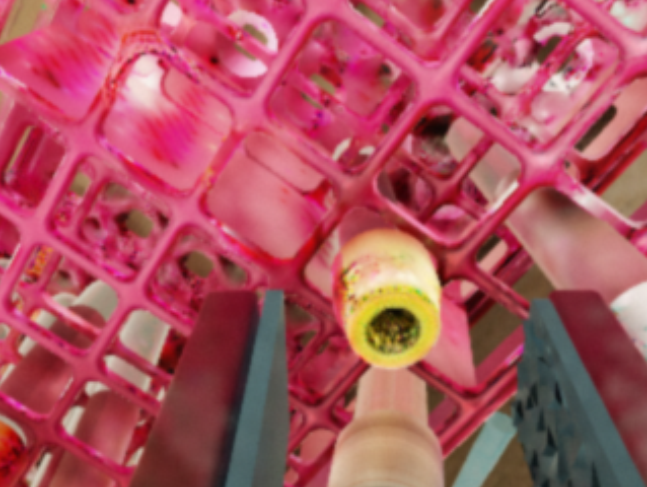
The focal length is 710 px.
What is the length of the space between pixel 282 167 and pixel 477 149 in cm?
4.1

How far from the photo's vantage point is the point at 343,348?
0.199 metres

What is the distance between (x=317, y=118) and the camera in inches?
6.95

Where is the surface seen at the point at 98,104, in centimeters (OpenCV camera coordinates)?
(-3.5, -2.1, 11.3)

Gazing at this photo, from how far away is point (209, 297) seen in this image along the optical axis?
8.1 centimetres

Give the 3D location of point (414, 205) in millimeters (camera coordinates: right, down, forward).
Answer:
(23, -9, 179)

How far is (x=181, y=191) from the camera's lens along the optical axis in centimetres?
11.7

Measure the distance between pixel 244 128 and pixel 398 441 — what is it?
0.052 meters

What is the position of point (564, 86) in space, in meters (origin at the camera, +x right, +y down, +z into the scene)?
(0.055, -0.036, 0.163)

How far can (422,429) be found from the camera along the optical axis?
100mm

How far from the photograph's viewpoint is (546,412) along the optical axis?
0.240 feet

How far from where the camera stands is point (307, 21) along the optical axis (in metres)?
0.102

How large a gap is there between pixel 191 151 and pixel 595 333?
0.085m

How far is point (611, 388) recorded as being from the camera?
6.4 cm

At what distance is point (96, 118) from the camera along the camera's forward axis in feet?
0.373

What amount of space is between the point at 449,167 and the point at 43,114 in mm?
97
